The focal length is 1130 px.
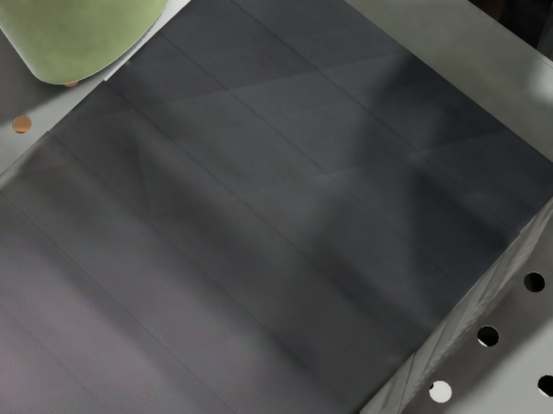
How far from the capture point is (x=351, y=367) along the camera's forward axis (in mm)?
280

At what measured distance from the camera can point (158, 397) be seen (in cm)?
28.0

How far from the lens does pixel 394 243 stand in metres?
0.291

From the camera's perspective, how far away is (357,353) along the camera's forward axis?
28.1cm

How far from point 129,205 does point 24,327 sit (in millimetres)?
41

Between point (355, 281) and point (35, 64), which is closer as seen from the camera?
point (355, 281)

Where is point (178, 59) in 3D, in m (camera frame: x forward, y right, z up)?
(0.312, -0.027, 0.041)

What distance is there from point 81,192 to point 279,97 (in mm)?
59

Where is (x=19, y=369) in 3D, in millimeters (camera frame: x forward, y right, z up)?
(284, -65, -41)

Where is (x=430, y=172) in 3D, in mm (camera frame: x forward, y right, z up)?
(297, 41, 9)

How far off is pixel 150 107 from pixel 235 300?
0.060m

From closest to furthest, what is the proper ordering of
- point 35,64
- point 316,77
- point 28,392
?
1. point 28,392
2. point 316,77
3. point 35,64

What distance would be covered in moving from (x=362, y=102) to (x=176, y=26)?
57mm

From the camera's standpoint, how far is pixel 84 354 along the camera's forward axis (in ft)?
0.934

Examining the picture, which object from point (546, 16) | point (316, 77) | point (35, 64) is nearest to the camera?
point (316, 77)

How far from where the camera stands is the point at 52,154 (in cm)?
30.4

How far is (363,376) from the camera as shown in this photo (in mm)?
279

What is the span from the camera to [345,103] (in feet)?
1.000

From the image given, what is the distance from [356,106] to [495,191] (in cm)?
4.4

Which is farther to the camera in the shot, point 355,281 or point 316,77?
point 316,77

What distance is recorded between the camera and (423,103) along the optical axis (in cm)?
30.4

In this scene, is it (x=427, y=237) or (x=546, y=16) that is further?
(x=546, y=16)
